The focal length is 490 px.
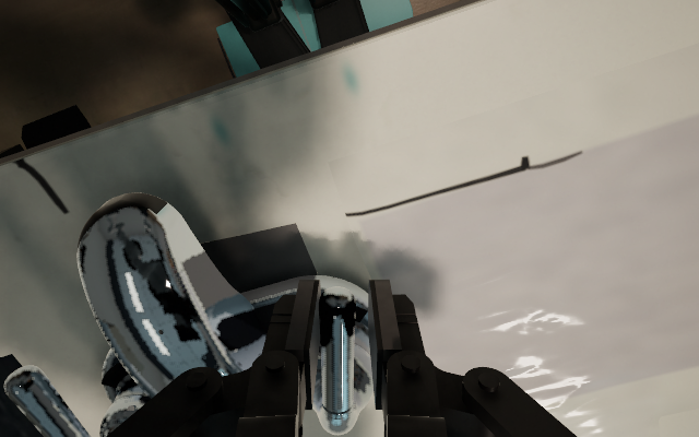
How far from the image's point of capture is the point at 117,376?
236 millimetres

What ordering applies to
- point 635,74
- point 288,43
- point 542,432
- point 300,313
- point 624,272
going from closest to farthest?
point 542,432
point 300,313
point 635,74
point 624,272
point 288,43

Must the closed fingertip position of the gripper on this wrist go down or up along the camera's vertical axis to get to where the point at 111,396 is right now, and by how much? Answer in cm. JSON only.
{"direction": "down", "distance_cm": 5.6}

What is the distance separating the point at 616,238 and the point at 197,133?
19.0 cm

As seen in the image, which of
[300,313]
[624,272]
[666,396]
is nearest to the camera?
[300,313]

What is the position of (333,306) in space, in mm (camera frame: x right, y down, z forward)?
(-5, 27, 153)

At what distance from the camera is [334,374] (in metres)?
0.165

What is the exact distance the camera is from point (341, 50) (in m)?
0.186

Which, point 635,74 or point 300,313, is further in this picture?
point 635,74

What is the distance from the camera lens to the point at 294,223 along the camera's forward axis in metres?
0.217

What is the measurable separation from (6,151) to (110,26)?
12.08 inches

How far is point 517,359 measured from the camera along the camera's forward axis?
0.253 meters

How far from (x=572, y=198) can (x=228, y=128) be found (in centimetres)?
14.9

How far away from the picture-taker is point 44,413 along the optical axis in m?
0.172

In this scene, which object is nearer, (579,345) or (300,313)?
(300,313)

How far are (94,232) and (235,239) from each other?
6.4 centimetres

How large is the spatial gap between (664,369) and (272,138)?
0.234 m

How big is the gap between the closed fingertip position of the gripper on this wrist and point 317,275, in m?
0.066

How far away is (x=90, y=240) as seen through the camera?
167 mm

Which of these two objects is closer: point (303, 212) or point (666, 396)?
point (303, 212)

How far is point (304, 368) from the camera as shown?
5.24 inches

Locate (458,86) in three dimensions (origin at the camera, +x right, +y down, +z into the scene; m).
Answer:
(0.043, -0.052, 0.192)

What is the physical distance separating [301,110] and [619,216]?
0.482 ft

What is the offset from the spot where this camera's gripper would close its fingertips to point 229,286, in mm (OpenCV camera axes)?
(-48, -4, 40)

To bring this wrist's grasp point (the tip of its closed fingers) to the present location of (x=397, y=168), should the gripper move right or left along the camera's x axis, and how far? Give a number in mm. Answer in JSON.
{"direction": "right", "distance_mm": 22}

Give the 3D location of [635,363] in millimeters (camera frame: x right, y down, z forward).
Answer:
(149, 75, 255)

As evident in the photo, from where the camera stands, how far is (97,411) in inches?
10.44
